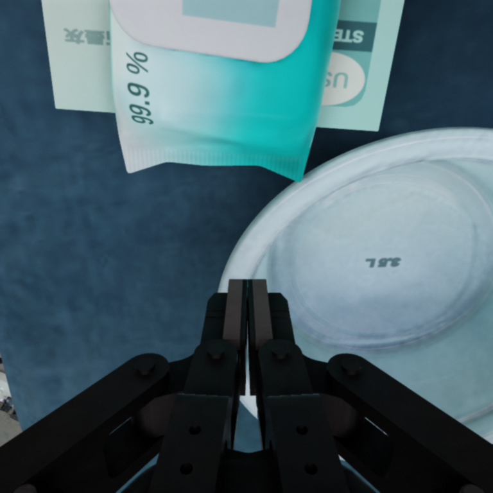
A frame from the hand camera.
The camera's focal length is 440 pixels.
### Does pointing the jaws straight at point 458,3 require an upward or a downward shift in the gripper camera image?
up

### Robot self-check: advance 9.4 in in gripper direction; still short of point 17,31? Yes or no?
no

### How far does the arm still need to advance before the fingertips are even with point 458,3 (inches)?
7.2 in

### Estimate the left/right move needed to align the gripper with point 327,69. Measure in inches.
right by 1.3 in

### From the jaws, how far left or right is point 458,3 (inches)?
right by 5.2 in

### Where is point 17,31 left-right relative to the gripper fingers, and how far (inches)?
left by 5.9 in

